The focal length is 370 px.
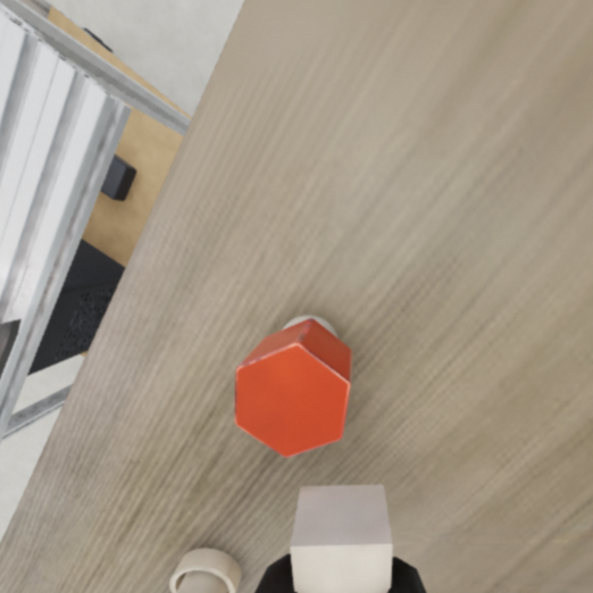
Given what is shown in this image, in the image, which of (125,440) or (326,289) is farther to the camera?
(125,440)

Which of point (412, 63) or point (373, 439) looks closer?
point (412, 63)

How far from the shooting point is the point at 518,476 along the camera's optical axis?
0.598 feet

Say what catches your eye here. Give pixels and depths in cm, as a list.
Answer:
- white arch block (351, 541): 8.9 cm
- red hexagonal prism (277, 404): 12.5 cm
- wooden ring (214, 560): 21.4 cm

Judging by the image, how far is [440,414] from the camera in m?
0.19

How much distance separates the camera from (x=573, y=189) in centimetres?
16.7

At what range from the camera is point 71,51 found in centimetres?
39.2

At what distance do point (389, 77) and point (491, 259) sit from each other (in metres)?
0.09

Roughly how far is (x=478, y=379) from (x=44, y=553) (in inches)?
12.13

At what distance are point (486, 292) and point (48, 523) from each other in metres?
0.30

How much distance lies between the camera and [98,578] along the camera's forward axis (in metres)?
0.24

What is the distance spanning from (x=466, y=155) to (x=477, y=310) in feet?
0.22

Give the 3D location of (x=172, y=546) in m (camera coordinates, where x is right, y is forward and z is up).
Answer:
(-0.083, 0.228, -0.172)

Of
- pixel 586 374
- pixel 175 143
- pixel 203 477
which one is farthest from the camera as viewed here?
pixel 175 143

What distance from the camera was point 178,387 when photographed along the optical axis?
211 mm

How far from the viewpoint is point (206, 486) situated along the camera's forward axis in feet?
0.71

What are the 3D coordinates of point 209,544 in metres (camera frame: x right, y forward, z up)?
(-0.058, 0.224, -0.169)

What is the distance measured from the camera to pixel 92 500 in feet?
0.76
